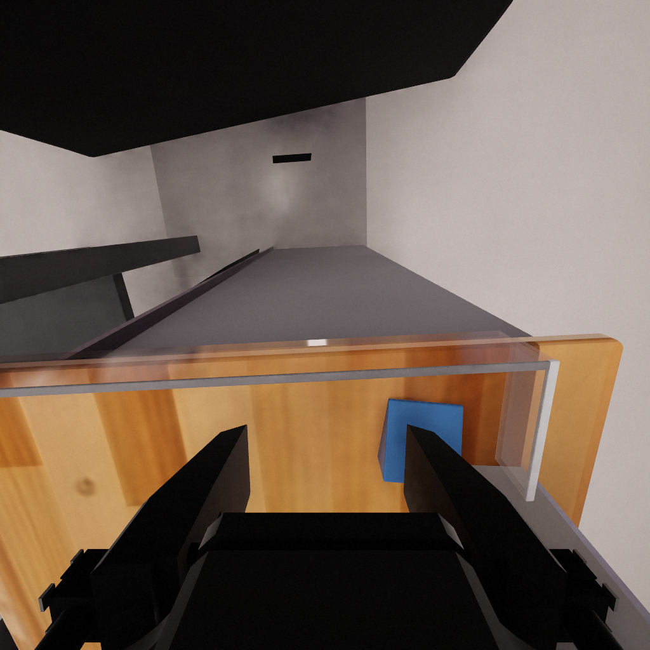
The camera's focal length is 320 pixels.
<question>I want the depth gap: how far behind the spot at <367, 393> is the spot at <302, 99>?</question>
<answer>The gap is 51.3 centimetres.</answer>
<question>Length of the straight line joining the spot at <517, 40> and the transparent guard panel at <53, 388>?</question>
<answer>About 96.6 centimetres, straight-line.</answer>
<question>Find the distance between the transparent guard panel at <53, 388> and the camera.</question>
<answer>Looks like 10.1 centimetres.</answer>
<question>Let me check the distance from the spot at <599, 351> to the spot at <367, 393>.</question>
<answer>Around 9.0 centimetres, point to point.</answer>
